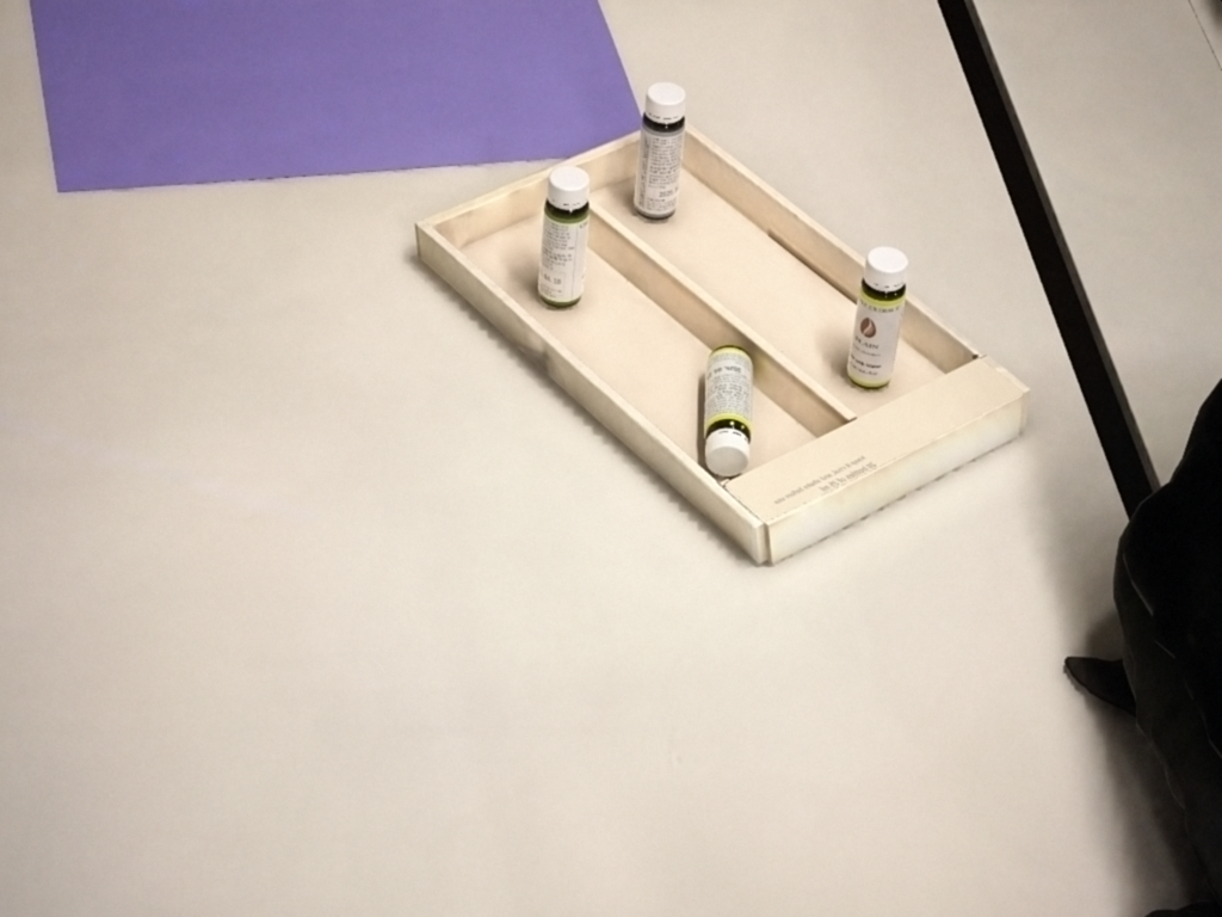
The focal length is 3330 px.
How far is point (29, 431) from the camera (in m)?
1.652
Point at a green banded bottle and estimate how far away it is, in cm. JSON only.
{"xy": [551, 283], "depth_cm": 173.8}
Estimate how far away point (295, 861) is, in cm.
145.1
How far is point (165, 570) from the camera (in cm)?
158.4
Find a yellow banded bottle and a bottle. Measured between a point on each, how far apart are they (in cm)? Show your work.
Yellow banded bottle: at (874, 325), depth ≈ 168.7 cm
Bottle: at (724, 405), depth ≈ 166.3 cm
Difference across the image ≈ 8.7 cm
Depth difference = 168.7 − 166.3 = 2.4 cm
Total distance = √(difference across the image² + depth difference²) = √(8.7² + 2.4²) = 9.0 cm
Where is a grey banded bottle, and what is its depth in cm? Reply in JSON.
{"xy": [656, 177], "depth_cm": 179.2}
